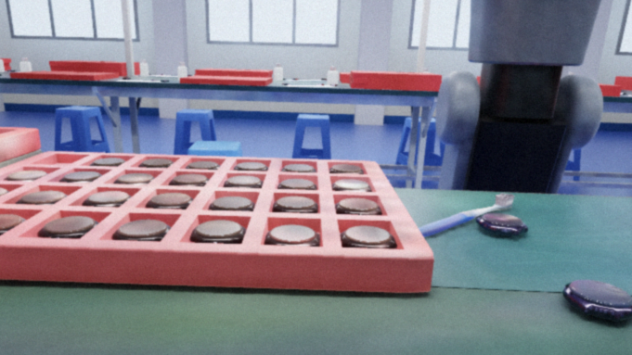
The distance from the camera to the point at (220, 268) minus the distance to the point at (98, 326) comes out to 5.1 centimetres.
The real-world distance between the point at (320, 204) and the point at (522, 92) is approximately 54.6 centimetres.
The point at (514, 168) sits 89.3 centimetres from the camera.
